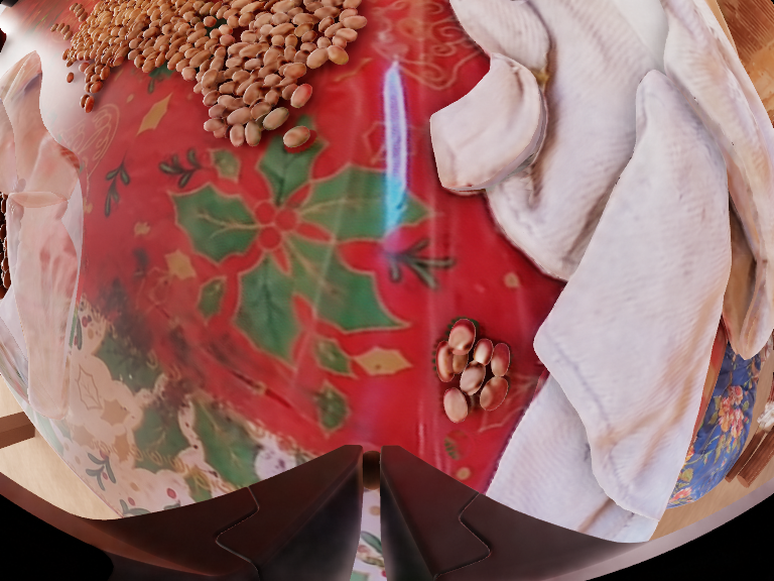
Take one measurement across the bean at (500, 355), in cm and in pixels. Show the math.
Real size ≈ 1.0 cm
Edge pixels: (500, 342), (500, 376)
Size in the image = 376 − 342 = 34 px
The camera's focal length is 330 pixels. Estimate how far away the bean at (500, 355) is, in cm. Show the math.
Depth = focal length × real size ÷ size in the image = 330 × 1.0 ÷ 34 = 9.7 cm
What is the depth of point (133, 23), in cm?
10.5
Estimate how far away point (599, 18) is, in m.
0.07
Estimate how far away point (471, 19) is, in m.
0.10
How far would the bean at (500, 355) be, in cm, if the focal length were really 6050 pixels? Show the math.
Depth = focal length × real size ÷ size in the image = 6050 × 1.0 ÷ 34 = 177.9 cm
